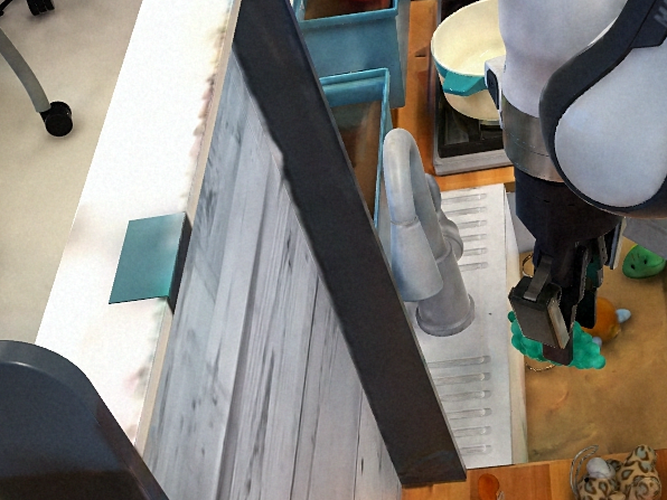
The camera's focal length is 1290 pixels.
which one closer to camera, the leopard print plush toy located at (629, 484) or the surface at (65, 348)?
the surface at (65, 348)
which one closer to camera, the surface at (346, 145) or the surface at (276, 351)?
the surface at (276, 351)
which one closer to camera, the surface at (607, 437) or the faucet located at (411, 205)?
the faucet located at (411, 205)
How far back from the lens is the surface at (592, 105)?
639 millimeters
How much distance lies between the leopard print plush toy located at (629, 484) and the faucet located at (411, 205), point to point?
245 millimeters
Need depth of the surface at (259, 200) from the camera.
716 millimeters
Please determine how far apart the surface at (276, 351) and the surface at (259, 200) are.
84 millimeters
